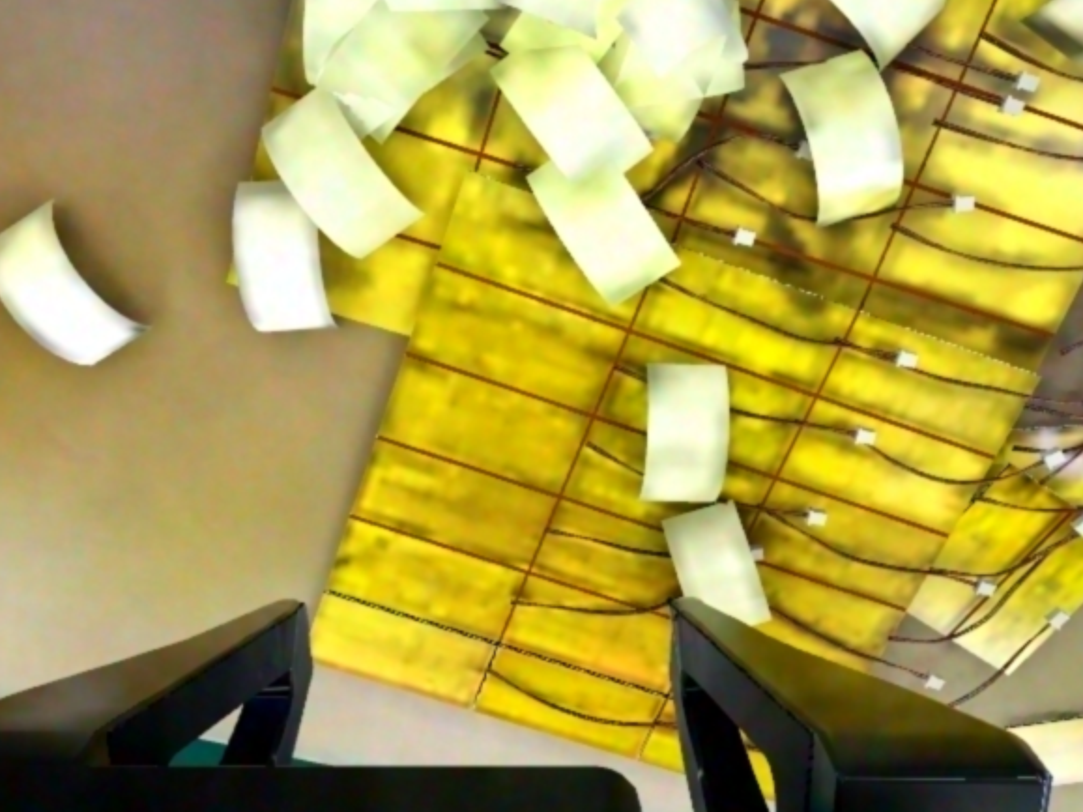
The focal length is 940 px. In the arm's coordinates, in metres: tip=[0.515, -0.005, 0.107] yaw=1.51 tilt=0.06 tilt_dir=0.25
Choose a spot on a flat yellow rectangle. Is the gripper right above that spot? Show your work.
Flat yellow rectangle: pixel (369, 655)
Spot straight below the gripper: (496, 437)
Gap right in the image ≈ -0.034 m
Gap up in the image ≈ -0.064 m
Image right, in the arm's axes = (cos(yaw), sin(yaw)) = (cos(1.51), sin(1.51)) = (0.061, 0.998)
Image up, in the arm's axes = (-sin(yaw), cos(yaw)) = (-0.998, 0.061)
Move = gap right · image right + gap up · image up = -0.034 · (0.061, 0.998) + (-0.064) · (-0.998, 0.061) = (0.062, -0.038) m
Goal = tip + move = (0.515, -0.005) + (0.062, -0.038) = (0.577, -0.043) m
Distance to move = √(0.062² + (-0.038)²) = 0.073 m
Lined up (within 0.02 m)? 0.073 ≥ 0.02, so no
